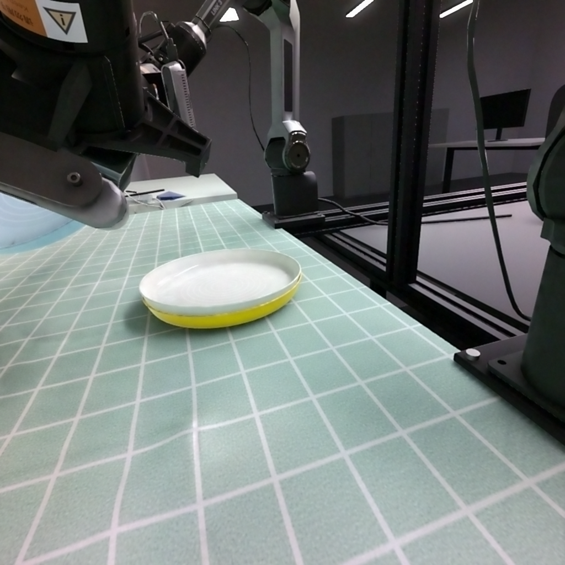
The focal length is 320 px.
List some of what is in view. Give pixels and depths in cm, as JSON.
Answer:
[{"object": "white plate", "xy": [201, 275], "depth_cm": 42.1}, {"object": "yellow plate", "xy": [189, 319], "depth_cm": 30.3}]

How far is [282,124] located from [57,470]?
62.0 cm

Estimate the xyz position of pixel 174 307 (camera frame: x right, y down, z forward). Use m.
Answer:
(-0.100, 0.023, 0.300)

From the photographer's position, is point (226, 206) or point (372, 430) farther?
point (226, 206)

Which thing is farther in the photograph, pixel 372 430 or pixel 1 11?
pixel 372 430

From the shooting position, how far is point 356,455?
7.09 inches

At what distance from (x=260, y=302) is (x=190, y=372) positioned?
91 millimetres

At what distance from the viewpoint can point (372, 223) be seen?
70.4 cm

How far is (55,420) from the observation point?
0.224 metres

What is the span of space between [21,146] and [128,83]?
0.066 m

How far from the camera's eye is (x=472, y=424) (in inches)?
7.58

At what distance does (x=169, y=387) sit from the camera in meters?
0.245

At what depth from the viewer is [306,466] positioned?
176 millimetres

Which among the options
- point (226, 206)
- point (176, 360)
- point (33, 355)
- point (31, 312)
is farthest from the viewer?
point (226, 206)

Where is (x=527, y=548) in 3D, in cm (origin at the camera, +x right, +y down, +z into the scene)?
(10.2, 11.1, 13.4)

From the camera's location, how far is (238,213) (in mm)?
853

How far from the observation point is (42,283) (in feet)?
1.569

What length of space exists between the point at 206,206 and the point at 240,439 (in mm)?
905
